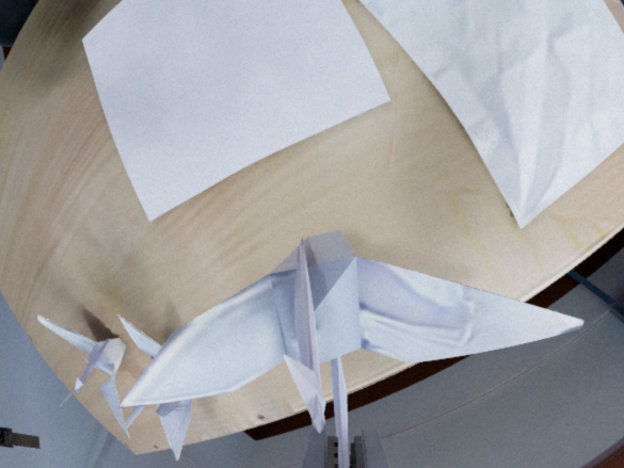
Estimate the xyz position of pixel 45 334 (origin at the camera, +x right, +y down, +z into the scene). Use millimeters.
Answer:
(-422, 143, 312)

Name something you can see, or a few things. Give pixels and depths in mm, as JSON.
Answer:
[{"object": "origami crane", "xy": [390, 310], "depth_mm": 93}, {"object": "white paper square", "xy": [553, 95], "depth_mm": 149}]

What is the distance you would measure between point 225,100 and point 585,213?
0.291 meters

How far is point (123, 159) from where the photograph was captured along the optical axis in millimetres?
210

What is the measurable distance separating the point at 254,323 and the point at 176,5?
0.792 feet

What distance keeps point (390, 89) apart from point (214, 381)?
190 mm

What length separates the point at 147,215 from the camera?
22.1 cm

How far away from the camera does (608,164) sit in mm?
152

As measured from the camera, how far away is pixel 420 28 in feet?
0.510

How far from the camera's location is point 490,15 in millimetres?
142

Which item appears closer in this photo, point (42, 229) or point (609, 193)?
point (609, 193)

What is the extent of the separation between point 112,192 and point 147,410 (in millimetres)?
291

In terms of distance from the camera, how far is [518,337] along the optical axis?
78 millimetres

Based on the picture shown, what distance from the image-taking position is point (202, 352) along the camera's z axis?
9.6 centimetres

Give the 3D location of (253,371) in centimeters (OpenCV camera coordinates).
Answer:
(-2.4, 5.3, 10.6)

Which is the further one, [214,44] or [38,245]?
[38,245]

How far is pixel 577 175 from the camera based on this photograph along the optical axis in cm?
16.0

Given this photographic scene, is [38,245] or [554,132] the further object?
[38,245]
